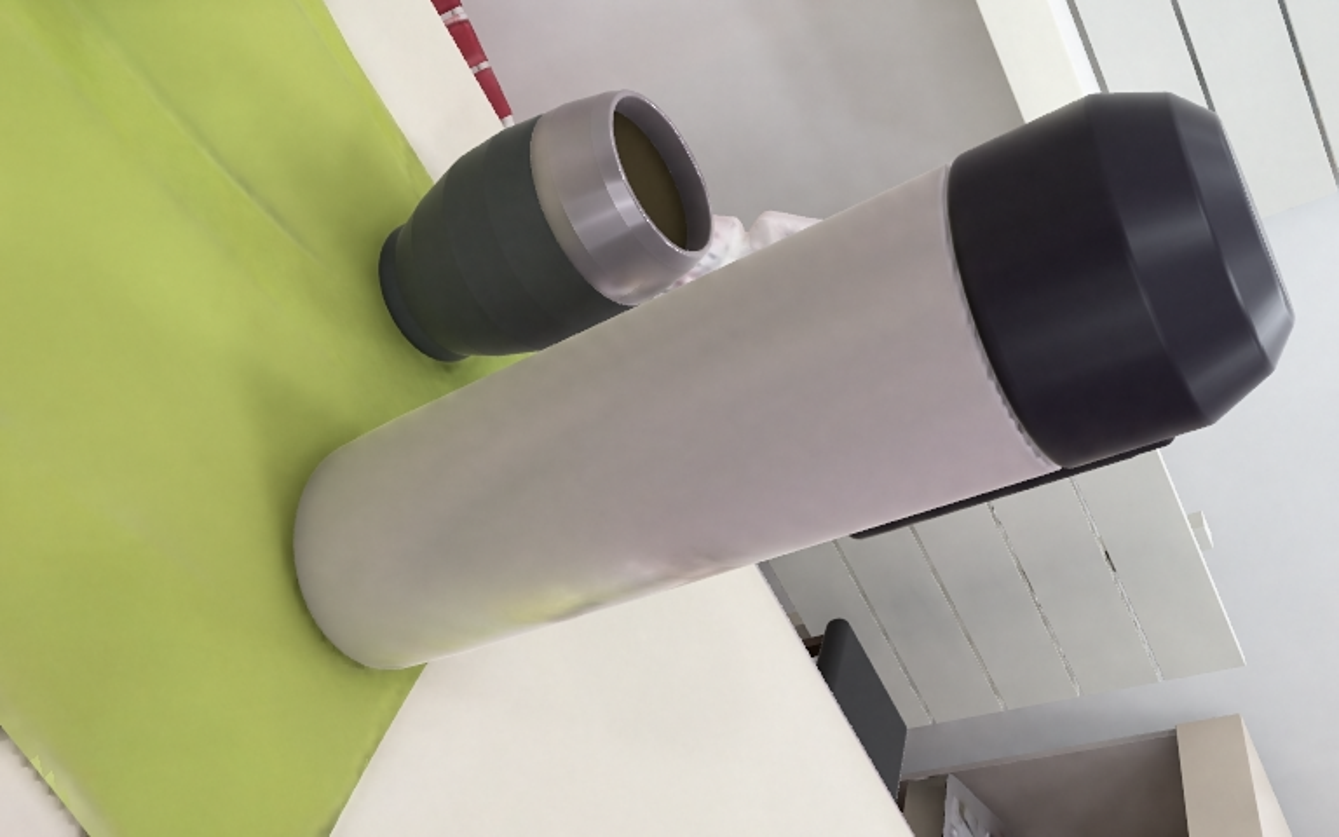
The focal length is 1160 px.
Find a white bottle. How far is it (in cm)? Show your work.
Position in the image: (550, 447)
Opposite edges: (669, 291), (753, 564)
Apparent size = √((753 − 669)² + (564 − 291)²) = 286 px
Actual size ≈ 7.6 cm
Depth = focal length × actual size / apparent size = 1160 × 7.6 / 286 = 30.8 cm
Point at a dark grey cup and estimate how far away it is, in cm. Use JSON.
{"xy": [515, 258], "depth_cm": 39.2}
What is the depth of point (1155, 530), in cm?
162.2
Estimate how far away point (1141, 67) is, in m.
1.638
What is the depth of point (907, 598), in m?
1.800
